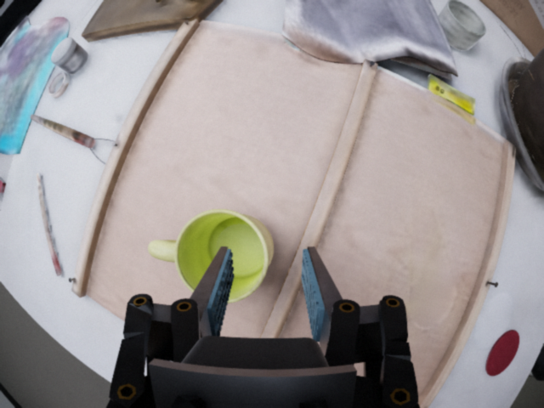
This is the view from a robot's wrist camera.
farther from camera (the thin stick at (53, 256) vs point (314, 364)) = thin stick at (53, 256)
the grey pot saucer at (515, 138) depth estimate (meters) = 0.25
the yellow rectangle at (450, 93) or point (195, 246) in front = point (195, 246)
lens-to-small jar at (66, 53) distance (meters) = 0.28
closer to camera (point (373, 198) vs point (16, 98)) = point (373, 198)
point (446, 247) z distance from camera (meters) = 0.28
